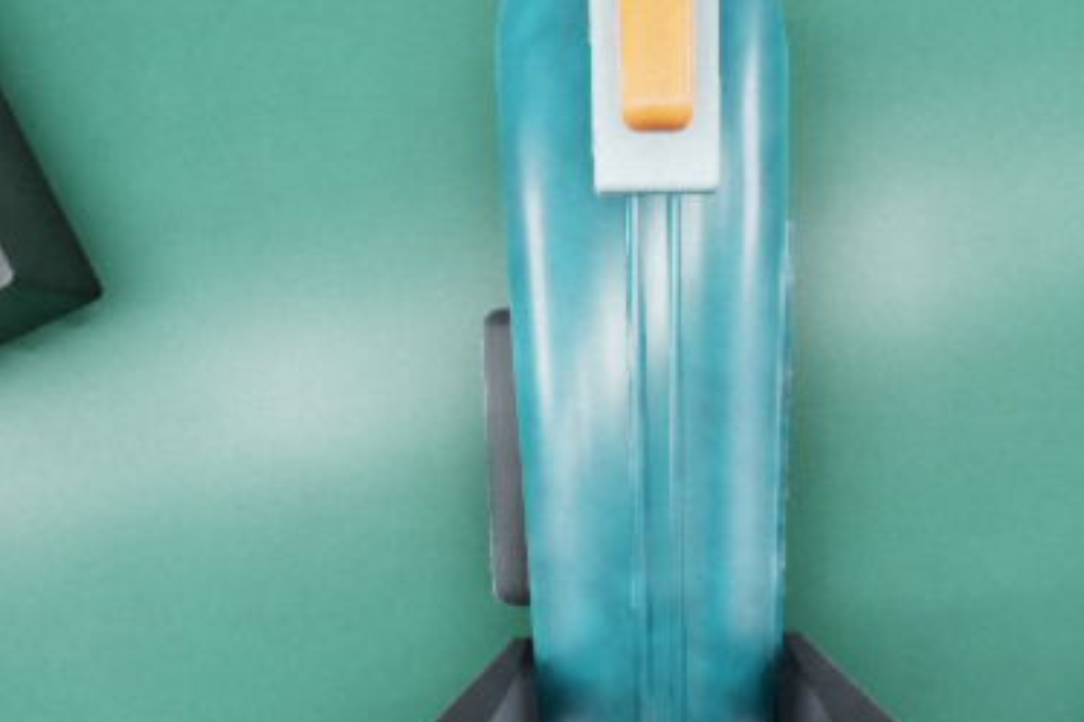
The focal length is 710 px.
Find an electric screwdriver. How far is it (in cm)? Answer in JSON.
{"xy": [607, 236], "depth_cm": 8.3}
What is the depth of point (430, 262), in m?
0.12
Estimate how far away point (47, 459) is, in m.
0.12
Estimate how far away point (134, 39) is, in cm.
11.8
